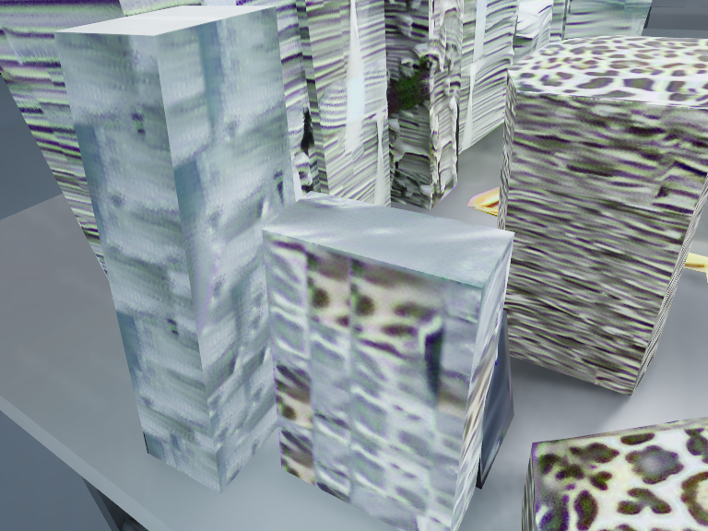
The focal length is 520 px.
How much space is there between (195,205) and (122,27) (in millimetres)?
97

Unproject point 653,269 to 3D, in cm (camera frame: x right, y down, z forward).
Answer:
(20.1, 0.3, 35.0)

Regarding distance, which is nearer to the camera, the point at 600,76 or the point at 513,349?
the point at 600,76

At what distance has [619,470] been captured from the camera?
297 millimetres

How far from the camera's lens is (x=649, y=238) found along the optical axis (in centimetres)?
34.0

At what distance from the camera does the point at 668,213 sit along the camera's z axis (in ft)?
1.062

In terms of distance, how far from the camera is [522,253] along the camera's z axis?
1.310 ft

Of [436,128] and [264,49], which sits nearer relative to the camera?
[264,49]

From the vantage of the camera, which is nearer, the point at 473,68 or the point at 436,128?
the point at 436,128

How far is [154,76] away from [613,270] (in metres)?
0.316

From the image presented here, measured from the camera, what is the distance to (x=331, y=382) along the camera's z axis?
1.040 ft

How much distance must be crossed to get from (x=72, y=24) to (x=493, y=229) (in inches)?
11.50

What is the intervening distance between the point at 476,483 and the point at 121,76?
33.1 cm

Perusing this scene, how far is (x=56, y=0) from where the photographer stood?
325 mm

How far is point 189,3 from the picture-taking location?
1.157 ft

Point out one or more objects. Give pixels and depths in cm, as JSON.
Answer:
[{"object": "pale grey rectangular block", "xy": [356, 411], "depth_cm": 31.6}]

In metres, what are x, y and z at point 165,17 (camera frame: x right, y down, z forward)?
(-0.104, -0.137, 0.288)

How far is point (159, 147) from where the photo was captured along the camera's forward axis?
264 millimetres
